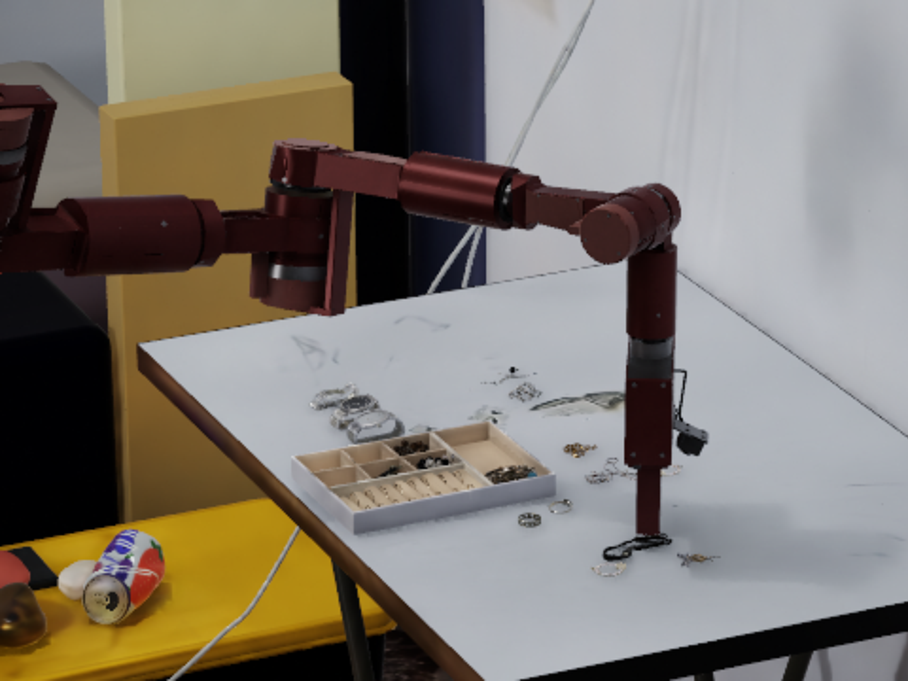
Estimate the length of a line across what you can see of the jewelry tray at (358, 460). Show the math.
Physical size ≈ 22.5 cm
Edge pixels: (312, 497), (535, 456)
Apparent size = sqrt((535 - 312)^2 + (497 - 456)^2) = 227 px
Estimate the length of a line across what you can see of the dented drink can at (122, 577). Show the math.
Physical size ≈ 7.0 cm
Edge pixels: (98, 561), (149, 595)
Apparent size = sqrt((149 - 98)^2 + (595 - 561)^2) = 61 px
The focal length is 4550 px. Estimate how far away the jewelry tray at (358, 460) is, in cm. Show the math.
Depth = focal length * physical size / apparent size = 4550 * 22.5 / 227 = 451.0 cm
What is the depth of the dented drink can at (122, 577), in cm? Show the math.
Depth = focal length * physical size / apparent size = 4550 * 7.0 / 61 = 522.1 cm
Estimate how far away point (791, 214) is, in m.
4.73
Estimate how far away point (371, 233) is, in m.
5.72
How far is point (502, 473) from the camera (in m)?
4.43
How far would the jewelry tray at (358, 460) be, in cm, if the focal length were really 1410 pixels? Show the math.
Depth = focal length * physical size / apparent size = 1410 * 22.5 / 227 = 139.8 cm
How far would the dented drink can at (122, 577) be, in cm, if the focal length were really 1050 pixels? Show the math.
Depth = focal length * physical size / apparent size = 1050 * 7.0 / 61 = 120.5 cm
